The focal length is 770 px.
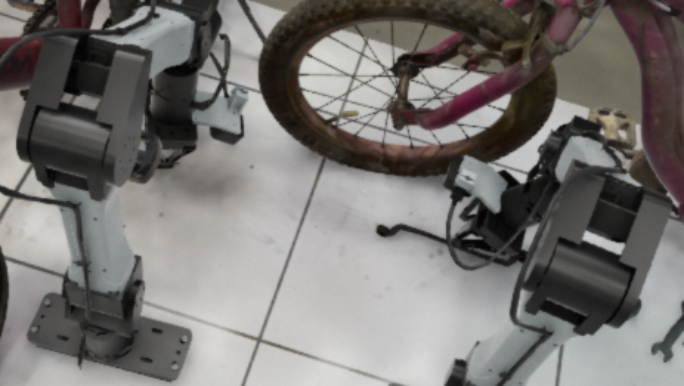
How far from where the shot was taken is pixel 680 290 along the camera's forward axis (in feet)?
3.83

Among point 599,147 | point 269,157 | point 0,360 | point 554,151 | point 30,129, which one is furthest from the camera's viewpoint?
point 269,157

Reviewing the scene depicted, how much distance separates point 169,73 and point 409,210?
0.43 m

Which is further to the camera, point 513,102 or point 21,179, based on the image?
point 21,179

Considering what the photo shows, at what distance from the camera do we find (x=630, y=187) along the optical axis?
2.288 feet

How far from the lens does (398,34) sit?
4.490 feet

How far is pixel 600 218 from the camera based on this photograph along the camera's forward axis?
2.298ft

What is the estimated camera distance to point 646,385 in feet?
3.54

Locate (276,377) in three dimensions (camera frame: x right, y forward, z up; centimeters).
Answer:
(-8.5, 101.1, -24.2)

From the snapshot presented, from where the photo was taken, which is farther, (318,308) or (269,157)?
(269,157)

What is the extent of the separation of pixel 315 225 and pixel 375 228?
9.1 centimetres

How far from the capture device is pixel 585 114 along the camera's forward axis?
1.33m

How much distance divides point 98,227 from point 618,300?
490 millimetres

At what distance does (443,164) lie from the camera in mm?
1169

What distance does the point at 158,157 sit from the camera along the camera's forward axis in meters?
0.90

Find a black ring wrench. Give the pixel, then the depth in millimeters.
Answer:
(386, 232), 1128 millimeters

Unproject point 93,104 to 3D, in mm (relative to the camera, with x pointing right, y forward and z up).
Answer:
(-388, 1202, 139)

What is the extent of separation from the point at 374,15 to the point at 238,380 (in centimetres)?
49.2

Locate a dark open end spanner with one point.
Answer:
[668, 355]
